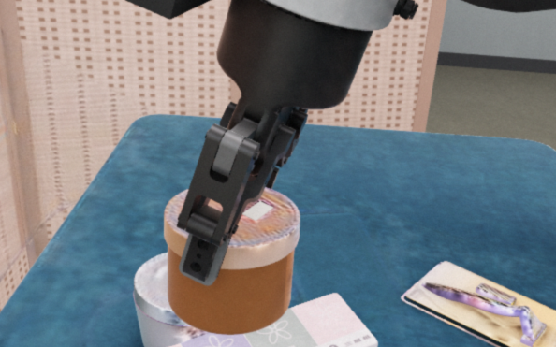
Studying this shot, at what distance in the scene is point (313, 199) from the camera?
89.8 cm

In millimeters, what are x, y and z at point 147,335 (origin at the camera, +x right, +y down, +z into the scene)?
(-114, 141, 596)

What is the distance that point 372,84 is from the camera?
150.4cm

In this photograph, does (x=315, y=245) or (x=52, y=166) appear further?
(x=52, y=166)

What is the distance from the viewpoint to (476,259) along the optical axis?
31.12 inches

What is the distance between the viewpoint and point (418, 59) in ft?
4.929

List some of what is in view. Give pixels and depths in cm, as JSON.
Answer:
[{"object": "yellow razor package", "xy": [440, 286], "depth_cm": 71.3}]

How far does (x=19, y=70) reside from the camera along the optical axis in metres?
1.378

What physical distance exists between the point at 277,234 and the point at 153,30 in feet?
3.433

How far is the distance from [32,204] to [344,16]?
1344 mm

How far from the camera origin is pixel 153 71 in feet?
4.604

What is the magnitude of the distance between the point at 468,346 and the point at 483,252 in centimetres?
18.1

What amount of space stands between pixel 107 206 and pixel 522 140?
682 millimetres

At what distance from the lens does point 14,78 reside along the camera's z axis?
1.385 metres

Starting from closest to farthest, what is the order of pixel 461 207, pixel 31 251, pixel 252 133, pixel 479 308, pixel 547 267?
1. pixel 252 133
2. pixel 479 308
3. pixel 547 267
4. pixel 461 207
5. pixel 31 251

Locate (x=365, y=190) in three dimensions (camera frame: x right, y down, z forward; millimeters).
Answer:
(119, 23, 931)

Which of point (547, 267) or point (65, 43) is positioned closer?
point (547, 267)

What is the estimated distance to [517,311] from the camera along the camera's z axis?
26.01 inches
